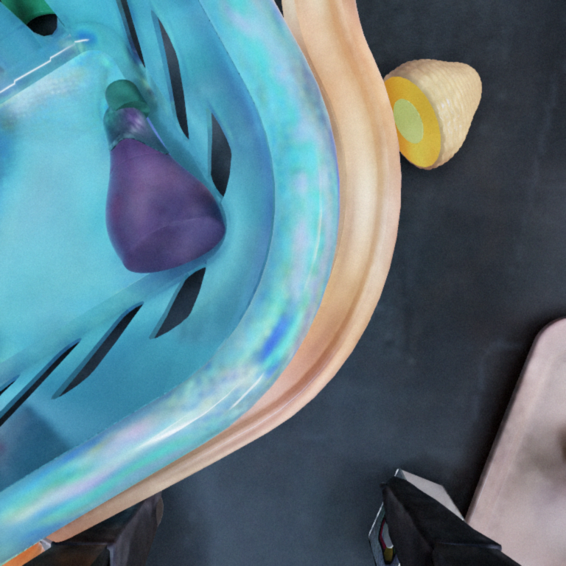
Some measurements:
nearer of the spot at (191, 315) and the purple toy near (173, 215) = The spot at (191, 315).
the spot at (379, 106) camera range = 6.9 centimetres.
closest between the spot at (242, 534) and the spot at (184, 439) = The spot at (184, 439).
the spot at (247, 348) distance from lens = 6.7 centimetres.
